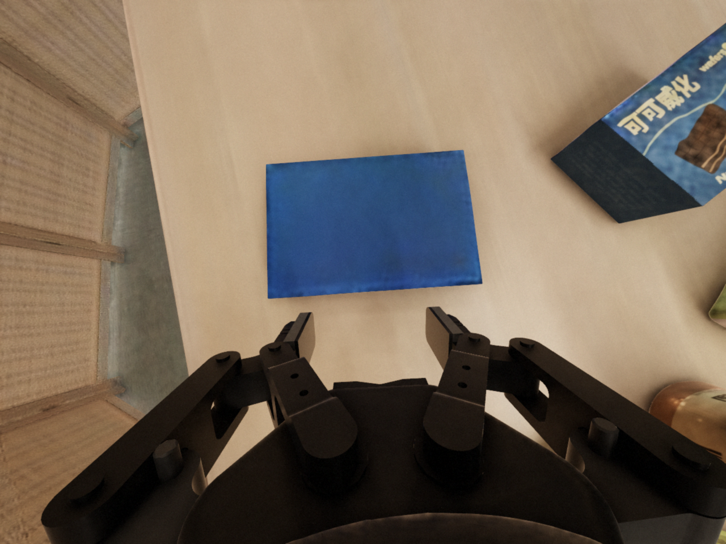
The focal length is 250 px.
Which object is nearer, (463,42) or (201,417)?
(201,417)

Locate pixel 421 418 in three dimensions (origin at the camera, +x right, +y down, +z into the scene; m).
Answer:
(0.016, 0.039, 0.067)

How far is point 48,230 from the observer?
79.4 cm

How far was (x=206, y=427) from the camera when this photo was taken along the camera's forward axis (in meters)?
0.078

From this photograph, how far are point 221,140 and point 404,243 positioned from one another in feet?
0.695

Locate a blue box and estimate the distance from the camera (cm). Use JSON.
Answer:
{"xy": [410, 202], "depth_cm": 19.0}

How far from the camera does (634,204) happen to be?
19.8 cm

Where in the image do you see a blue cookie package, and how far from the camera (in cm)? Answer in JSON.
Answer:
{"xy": [661, 123], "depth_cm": 17.2}

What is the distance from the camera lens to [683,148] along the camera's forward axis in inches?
6.67

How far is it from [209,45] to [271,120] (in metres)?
0.112

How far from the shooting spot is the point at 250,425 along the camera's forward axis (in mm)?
215

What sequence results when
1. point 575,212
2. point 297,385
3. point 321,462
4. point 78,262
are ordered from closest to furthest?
point 321,462
point 297,385
point 575,212
point 78,262

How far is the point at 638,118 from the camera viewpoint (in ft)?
0.570

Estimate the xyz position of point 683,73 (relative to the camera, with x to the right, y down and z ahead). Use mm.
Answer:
(224, -139, 176)

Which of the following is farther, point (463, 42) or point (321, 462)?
point (463, 42)

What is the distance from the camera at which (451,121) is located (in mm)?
240

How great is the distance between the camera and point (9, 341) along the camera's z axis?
0.689 m

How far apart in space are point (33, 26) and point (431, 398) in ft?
4.438

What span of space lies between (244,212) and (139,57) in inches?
8.26
